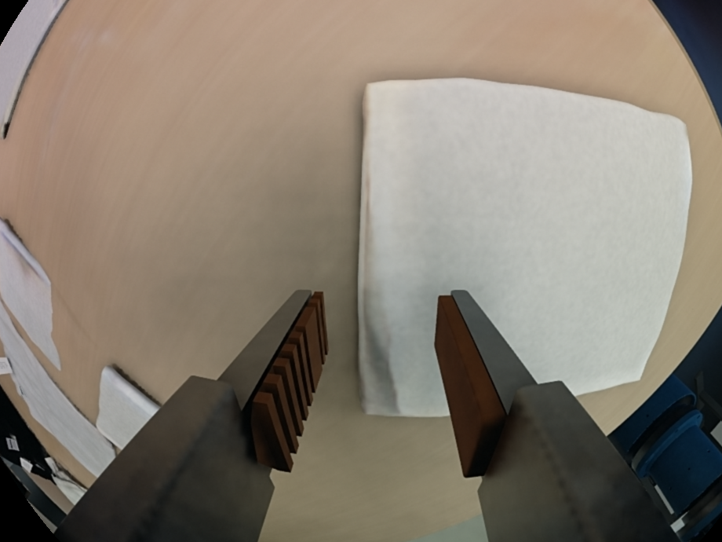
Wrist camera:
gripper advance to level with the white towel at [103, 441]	1.8 in.
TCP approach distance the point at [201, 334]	1.9 in.
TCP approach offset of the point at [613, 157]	1.4 in.
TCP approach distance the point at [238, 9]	1.9 in.
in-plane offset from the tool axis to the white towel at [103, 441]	Left: 12.4 in and down: 8.7 in.
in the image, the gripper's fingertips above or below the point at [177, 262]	Below.
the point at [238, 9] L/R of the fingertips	Left.
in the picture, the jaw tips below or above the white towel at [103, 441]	Above.
